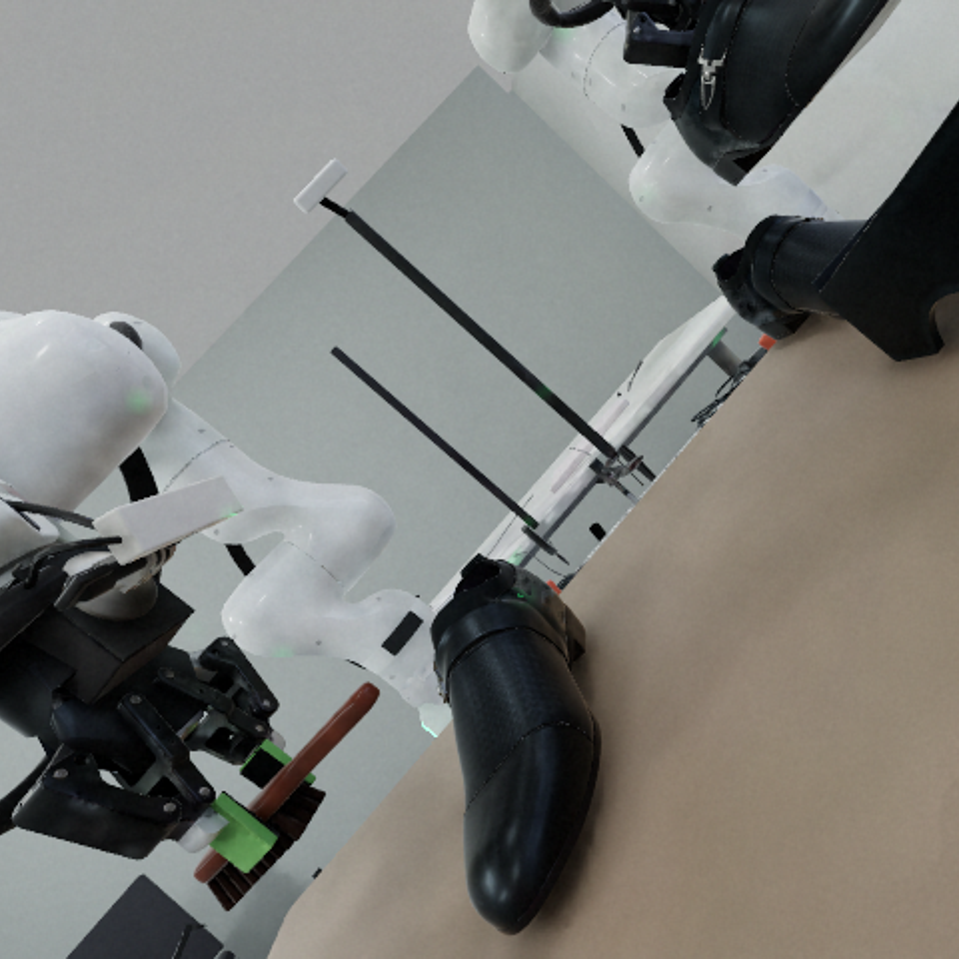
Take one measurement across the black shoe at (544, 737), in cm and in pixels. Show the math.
True size: about 7.9 cm
Endpoints: (457, 750), (599, 729)
Size in the image = sqrt((599 - 457)^2 + (750 - 729)^2) = 144 px
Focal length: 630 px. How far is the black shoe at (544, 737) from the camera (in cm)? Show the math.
Depth = focal length * true size / size in the image = 630 * 7.9 / 144 = 34.6 cm
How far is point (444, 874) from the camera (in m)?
0.381
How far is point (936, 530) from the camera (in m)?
0.243
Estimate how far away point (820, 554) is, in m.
0.299
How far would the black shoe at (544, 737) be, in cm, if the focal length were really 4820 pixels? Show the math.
Depth = focal length * true size / size in the image = 4820 * 7.9 / 144 = 264.4 cm
